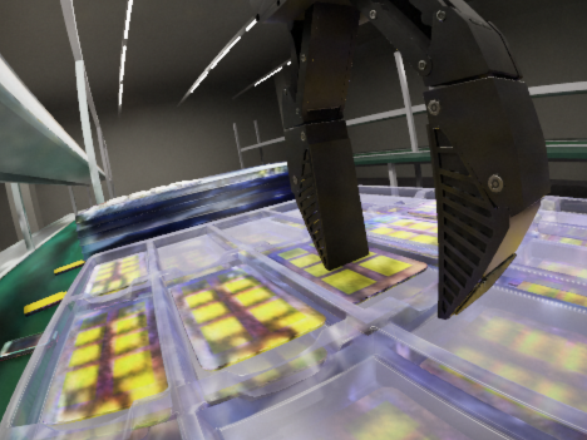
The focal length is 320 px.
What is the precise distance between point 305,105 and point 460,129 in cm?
8.5

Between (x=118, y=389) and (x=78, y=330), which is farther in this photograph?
(x=78, y=330)

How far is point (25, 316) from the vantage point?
42.6 cm

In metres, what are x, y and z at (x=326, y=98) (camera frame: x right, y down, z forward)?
(0.016, -0.059, 0.147)

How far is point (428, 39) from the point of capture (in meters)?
0.08

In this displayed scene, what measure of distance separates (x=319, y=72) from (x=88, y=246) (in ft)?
1.79

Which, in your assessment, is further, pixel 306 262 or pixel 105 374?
pixel 306 262

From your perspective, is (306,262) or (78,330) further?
(306,262)

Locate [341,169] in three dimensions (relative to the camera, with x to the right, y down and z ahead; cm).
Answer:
(2.4, -2.5, 15.9)

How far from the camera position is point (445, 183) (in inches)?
3.41

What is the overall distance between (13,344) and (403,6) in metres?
0.56

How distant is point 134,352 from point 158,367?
0.062 feet

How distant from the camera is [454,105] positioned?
7.5cm

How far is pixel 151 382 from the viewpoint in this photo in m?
0.09

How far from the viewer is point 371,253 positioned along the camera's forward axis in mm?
175

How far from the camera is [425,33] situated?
8.4cm

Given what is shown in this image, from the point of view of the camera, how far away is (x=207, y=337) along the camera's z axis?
11.7cm

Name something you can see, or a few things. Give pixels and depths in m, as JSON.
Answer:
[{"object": "stacked plastic tray", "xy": [220, 181], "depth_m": 0.591}]
